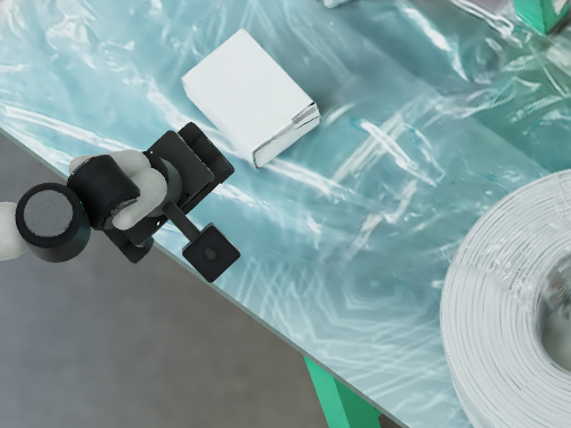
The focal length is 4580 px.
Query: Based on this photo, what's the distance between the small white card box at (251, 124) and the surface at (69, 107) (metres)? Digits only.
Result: 0.21
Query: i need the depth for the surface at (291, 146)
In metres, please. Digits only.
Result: 4.66
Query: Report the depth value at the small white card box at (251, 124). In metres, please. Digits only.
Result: 4.61
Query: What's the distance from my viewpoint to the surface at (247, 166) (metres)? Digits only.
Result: 4.66
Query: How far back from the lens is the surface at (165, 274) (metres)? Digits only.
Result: 5.41
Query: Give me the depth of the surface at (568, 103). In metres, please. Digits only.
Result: 4.65
